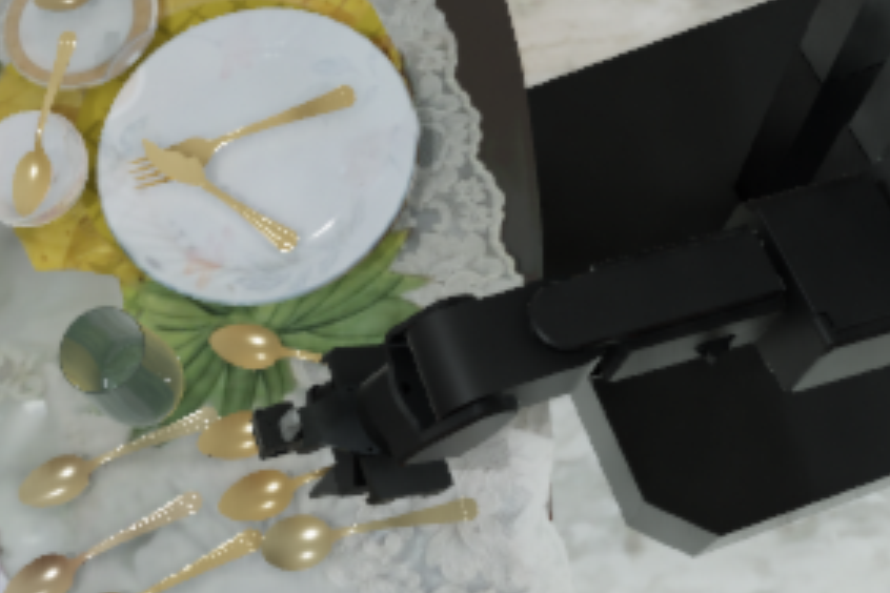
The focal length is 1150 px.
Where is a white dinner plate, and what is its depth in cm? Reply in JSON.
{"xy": [250, 77], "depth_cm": 97.8}
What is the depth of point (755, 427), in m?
1.32
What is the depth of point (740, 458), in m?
1.31
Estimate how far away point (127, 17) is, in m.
1.02
